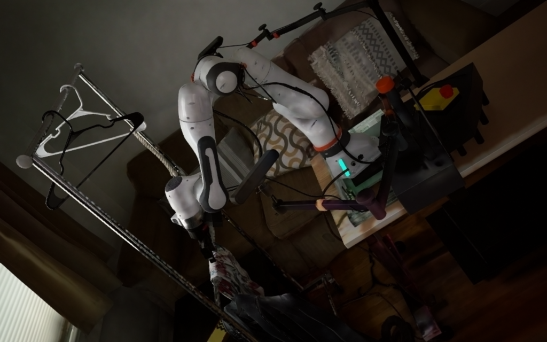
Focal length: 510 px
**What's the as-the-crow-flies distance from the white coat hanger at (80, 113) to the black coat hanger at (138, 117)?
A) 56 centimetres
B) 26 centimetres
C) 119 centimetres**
B)

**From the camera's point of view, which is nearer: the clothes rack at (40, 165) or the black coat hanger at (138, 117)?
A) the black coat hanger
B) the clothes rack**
B)

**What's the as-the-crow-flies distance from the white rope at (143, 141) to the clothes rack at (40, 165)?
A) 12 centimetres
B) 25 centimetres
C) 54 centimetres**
C)

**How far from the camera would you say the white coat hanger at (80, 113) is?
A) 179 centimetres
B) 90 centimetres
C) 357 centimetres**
A)

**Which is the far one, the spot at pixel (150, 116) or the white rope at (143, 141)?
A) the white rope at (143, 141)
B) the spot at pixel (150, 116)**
B)

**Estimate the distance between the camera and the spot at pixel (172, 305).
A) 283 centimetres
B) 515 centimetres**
A)

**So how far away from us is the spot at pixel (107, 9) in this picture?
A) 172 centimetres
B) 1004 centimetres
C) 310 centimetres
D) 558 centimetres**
C)

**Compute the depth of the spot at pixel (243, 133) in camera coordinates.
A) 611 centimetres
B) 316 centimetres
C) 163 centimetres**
B)

